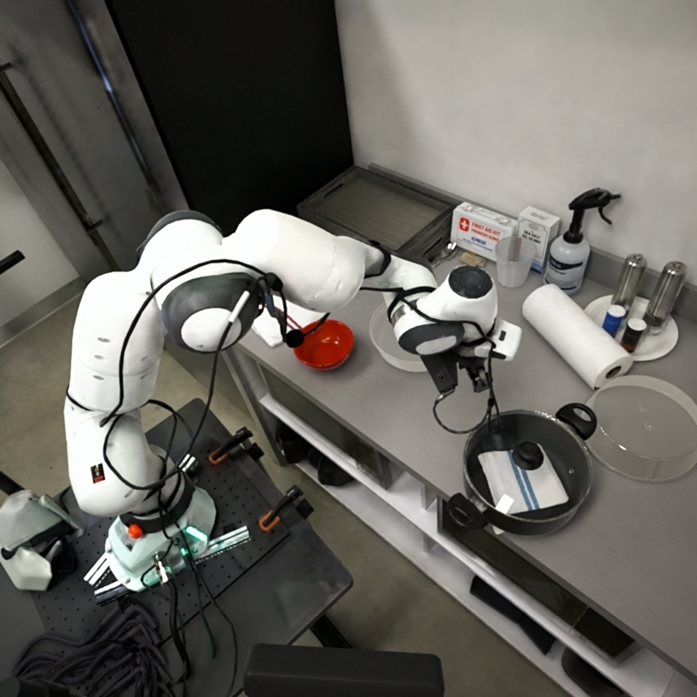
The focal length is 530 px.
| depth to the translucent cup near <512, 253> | 1.55 m |
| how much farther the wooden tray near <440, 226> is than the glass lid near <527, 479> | 0.62 m |
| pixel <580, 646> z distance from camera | 1.31 m |
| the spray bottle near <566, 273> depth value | 1.43 m |
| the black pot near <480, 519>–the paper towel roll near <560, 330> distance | 0.55 m |
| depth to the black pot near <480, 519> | 1.01 m |
